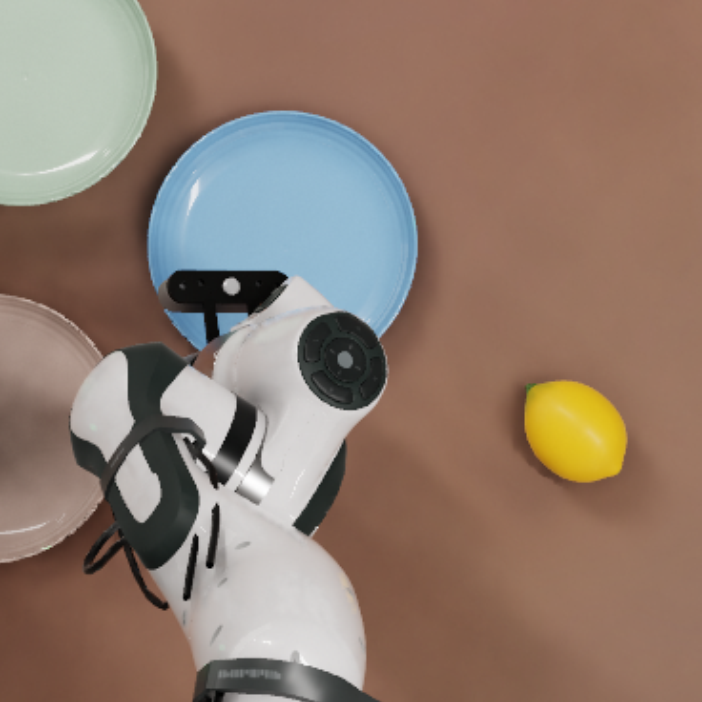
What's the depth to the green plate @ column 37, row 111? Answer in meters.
around 3.69 meters
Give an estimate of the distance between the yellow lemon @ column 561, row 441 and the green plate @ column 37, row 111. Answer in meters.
around 0.46 meters
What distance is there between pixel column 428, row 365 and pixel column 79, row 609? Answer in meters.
around 0.32 meters
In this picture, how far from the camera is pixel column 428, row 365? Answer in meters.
around 3.70 meters
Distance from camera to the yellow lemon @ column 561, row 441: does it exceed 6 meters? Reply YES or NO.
NO
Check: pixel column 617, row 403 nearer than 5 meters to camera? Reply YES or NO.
YES
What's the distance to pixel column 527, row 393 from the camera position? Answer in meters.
around 3.67 meters
